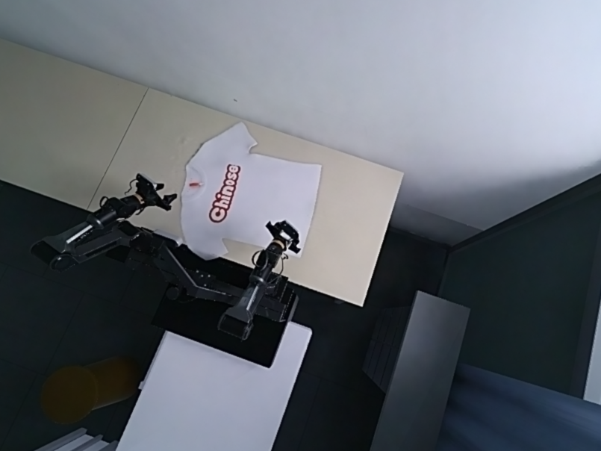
Input: Which of the surface at x=47, y=193 and the surface at x=91, y=219 is the camera farther from?
Output: surface at x=47, y=193
Input: Which of the surface at x=508, y=389 and the surface at x=280, y=62 is the camera farther from?
Output: surface at x=280, y=62
Input: Say the depth of the surface at x=47, y=142. Report lengths in m. Roughly is fine.
Output: 1.5
Input: What is the distance between the surface at x=47, y=142 and the surface at x=280, y=62, measured point to point? Report lengths in m. Roughly is fine.
Output: 1.2
Input: The surface at x=42, y=146 — depth? Report lengths in m. Roughly is fine.
Output: 1.5
Input: How far is the surface at x=16, y=50 from me, looking through this camera? Report lengths in m. Roughly is fine.
Output: 1.7
Input: In the actual world, the surface at x=42, y=146 is how far from the surface at x=508, y=389? Report lengths in m. Roughly is fine.
Output: 2.3
Input: Distance of the surface at x=16, y=50 relative to the surface at x=47, y=193? Report lengths in m. Roughly is fine.
Output: 0.8
